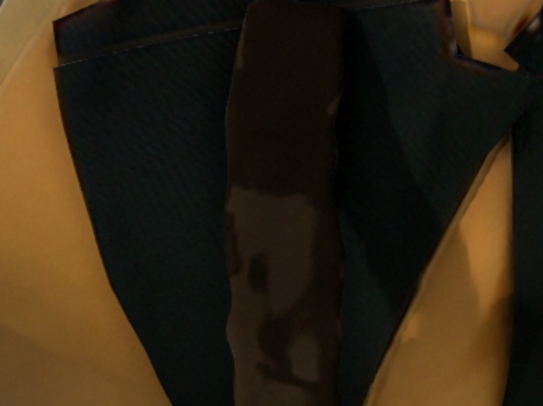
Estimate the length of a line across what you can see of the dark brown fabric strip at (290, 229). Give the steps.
Real span ≈ 2.4 cm
Edge pixels: (223, 230), (340, 229)
Apparent span = sqrt((340 - 223)^2 + (230 - 229)^2) = 117 px
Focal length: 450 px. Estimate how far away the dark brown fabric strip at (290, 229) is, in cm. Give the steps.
Distance = focal length * real span / apparent span = 450 * 2.4 / 117 = 9.2 cm
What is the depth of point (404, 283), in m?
0.130
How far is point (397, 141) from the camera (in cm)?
11.2
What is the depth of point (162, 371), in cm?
14.7
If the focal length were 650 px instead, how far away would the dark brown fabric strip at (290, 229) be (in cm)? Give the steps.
Distance = focal length * real span / apparent span = 650 * 2.4 / 117 = 13.3 cm
